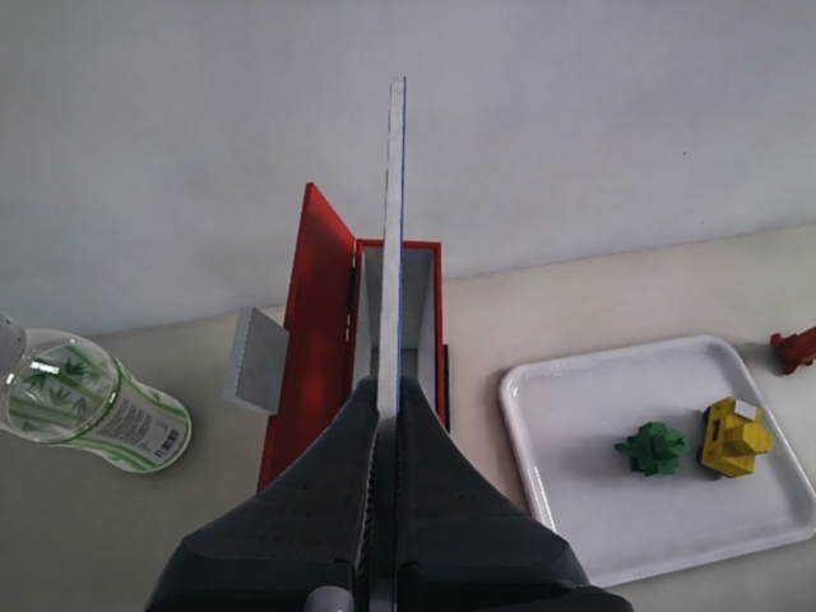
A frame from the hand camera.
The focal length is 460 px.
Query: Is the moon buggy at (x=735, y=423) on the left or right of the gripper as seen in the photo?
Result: The answer is right.
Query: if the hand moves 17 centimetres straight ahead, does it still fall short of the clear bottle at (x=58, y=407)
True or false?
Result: False
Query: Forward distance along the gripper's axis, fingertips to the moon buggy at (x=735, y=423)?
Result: 22.8 centimetres ahead.
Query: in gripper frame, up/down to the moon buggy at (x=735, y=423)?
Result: That's 18.9 centimetres down, gripper frame.
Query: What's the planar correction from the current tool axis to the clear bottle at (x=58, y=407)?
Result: Move 19.8 centimetres to the left and 8.7 centimetres down.
